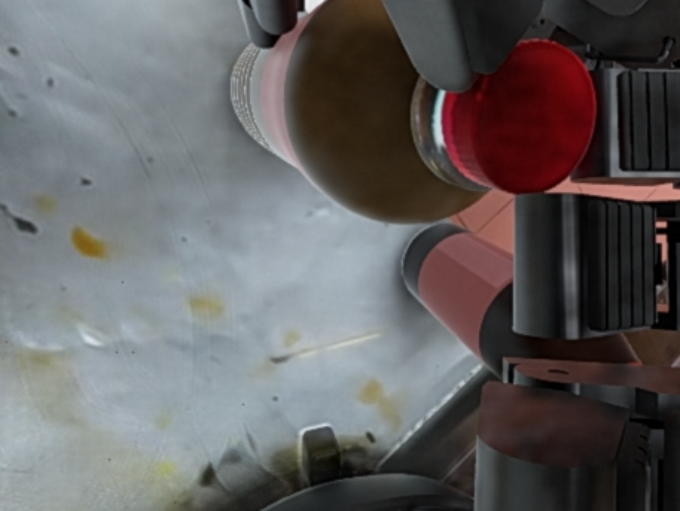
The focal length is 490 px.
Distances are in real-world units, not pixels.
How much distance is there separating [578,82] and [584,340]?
0.18m

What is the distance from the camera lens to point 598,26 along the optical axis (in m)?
0.19

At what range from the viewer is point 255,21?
6.63 inches

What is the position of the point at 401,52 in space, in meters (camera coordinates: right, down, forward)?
(0.016, -0.048, 0.107)

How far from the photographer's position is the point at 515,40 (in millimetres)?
76

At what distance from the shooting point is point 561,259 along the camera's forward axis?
7.1cm

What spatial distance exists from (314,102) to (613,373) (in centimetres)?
9.0

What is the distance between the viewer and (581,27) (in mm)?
195

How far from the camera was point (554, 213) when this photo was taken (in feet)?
0.23

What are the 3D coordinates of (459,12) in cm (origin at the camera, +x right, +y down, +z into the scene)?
(1.9, -3.7, 6.8)

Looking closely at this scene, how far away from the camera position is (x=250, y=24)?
17.2 centimetres

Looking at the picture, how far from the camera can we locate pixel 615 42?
0.19 metres

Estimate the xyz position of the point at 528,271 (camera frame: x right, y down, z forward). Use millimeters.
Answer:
(32, 2, 75)

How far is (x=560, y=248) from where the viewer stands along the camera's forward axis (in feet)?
0.23
